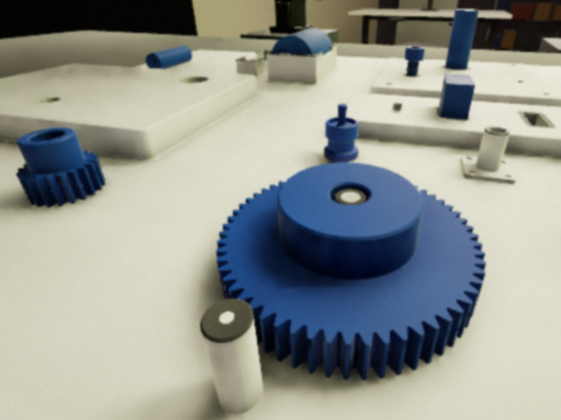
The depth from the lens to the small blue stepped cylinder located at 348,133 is 129 mm.
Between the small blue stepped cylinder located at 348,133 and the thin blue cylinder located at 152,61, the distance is 234 mm.
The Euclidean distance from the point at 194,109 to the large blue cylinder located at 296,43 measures 114 mm.
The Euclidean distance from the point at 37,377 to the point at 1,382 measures 6 mm.
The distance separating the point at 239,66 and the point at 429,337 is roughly 260 mm.
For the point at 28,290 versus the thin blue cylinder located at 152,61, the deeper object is the thin blue cylinder located at 152,61.
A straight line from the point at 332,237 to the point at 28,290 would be 74 mm long.
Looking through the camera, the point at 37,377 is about 71 mm away.
